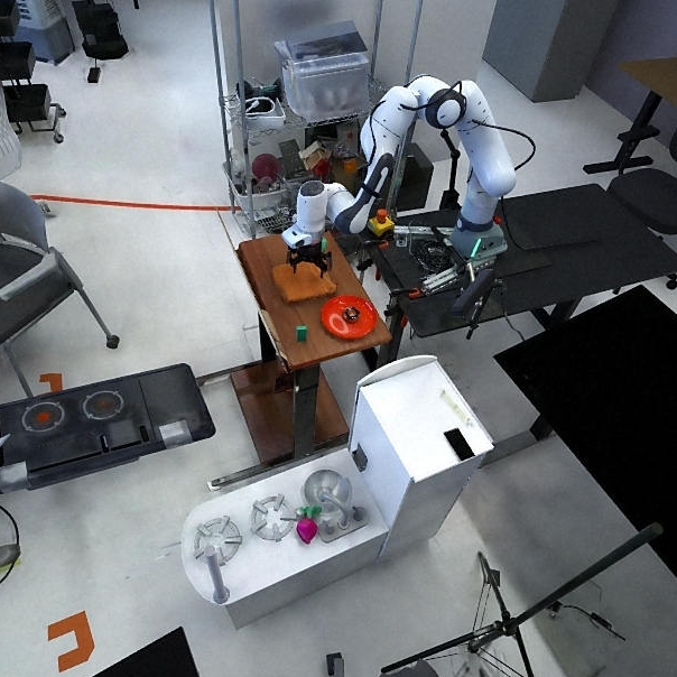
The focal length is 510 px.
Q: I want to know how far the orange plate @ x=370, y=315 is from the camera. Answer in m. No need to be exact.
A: 1.7 m
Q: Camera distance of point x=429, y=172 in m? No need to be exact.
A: 3.1 m
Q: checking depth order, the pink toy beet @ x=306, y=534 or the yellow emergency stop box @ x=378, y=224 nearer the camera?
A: the pink toy beet
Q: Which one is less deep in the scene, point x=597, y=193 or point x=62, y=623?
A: point x=62, y=623
